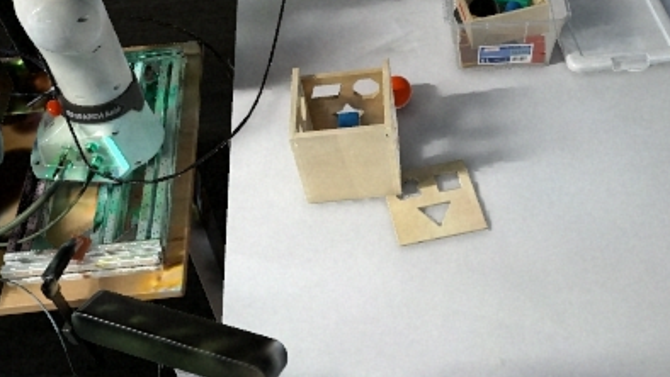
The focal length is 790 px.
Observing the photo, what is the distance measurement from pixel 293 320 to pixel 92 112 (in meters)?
0.49

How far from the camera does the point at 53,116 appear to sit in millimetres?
1329

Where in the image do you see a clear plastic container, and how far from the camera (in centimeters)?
[476,39], 124.3 centimeters

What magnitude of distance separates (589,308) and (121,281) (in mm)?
716

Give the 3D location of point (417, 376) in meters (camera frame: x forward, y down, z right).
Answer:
(0.970, 0.233, 0.102)

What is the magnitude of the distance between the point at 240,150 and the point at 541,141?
469mm

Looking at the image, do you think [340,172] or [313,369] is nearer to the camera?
[313,369]

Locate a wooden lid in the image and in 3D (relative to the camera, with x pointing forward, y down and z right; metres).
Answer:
(422, 228), at (1.105, 0.057, 0.124)

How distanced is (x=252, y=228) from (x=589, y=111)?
55.6cm

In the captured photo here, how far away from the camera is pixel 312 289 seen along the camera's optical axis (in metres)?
1.07

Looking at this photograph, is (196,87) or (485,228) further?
(196,87)

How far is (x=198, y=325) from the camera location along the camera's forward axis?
0.61 metres

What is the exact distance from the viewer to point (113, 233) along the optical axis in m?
1.28

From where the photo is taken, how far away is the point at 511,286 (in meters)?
1.03

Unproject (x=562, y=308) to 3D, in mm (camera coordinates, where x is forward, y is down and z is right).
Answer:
(1005, 156, 296)

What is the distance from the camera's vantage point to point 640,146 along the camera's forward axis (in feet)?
3.81

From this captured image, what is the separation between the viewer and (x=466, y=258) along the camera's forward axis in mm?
1071

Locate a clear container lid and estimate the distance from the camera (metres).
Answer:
(619, 39), 1.303 metres

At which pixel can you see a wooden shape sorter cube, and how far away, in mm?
(363, 158), 1087 mm

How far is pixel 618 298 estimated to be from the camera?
39.55 inches

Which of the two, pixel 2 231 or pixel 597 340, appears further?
pixel 2 231
